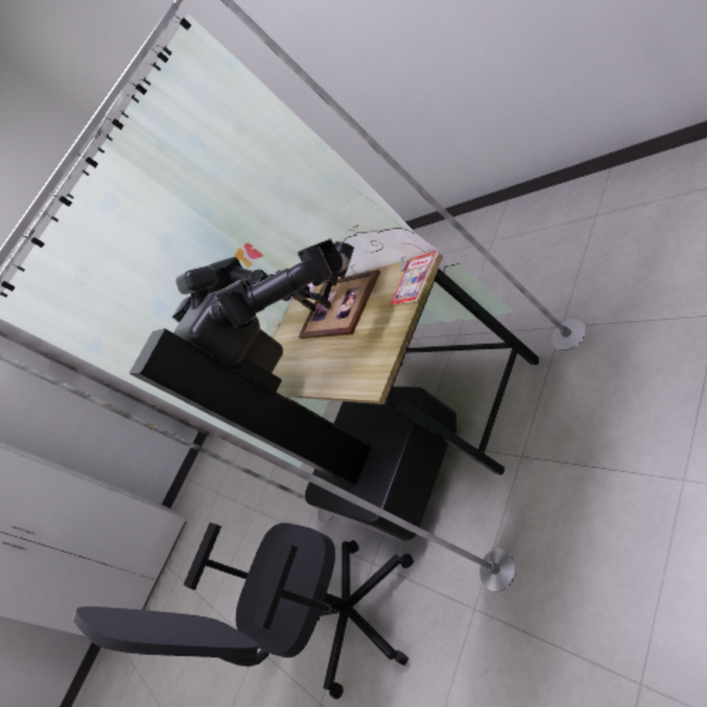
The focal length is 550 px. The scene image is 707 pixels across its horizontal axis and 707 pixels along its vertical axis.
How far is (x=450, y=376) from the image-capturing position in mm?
2733

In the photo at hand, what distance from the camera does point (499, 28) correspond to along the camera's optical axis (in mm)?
2244

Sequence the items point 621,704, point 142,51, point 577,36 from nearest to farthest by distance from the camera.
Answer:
point 142,51, point 621,704, point 577,36

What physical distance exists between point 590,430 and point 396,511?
0.800 metres

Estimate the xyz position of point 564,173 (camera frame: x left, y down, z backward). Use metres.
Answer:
(-1.065, -0.908, -2.781)

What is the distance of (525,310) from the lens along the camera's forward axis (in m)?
2.581

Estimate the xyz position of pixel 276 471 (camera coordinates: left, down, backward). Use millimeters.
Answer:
(492, 755, -3498)

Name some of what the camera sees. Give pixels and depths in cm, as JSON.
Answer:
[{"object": "brown framed cork board", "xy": [368, 286], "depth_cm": 219.4}, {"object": "red picture book", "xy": [412, 284], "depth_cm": 198.0}]

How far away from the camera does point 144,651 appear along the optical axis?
5.204 feet

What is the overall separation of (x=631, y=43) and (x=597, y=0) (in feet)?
0.707

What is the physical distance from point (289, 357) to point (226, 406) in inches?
19.85

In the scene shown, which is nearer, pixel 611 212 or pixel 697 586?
pixel 697 586

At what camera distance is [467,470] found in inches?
92.59

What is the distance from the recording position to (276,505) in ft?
10.831

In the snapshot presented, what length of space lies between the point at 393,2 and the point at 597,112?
0.994m

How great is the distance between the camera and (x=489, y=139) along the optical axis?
2.789 meters

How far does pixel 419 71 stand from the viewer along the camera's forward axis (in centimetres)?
258.6

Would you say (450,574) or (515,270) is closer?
(450,574)
